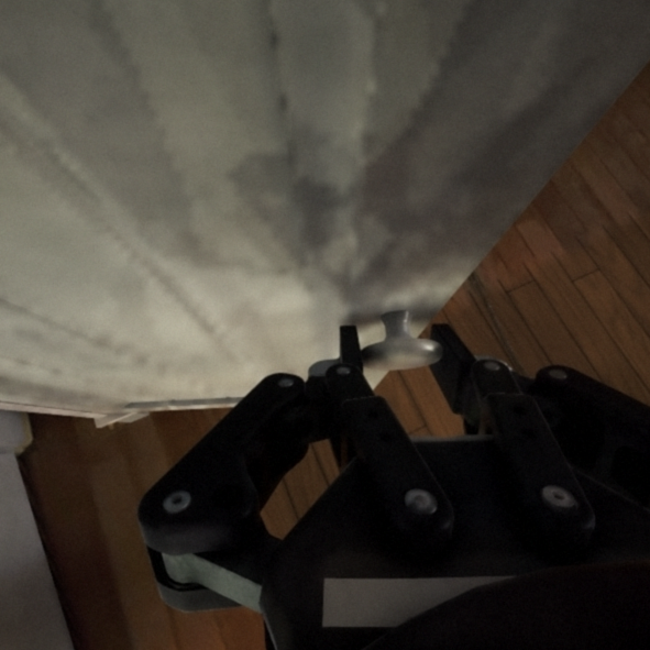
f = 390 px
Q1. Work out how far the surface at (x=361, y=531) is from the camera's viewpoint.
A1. approx. 7.3 centimeters

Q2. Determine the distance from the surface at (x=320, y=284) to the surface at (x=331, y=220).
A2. approx. 4.5 centimeters

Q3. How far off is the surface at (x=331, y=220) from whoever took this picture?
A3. approx. 9.5 centimeters

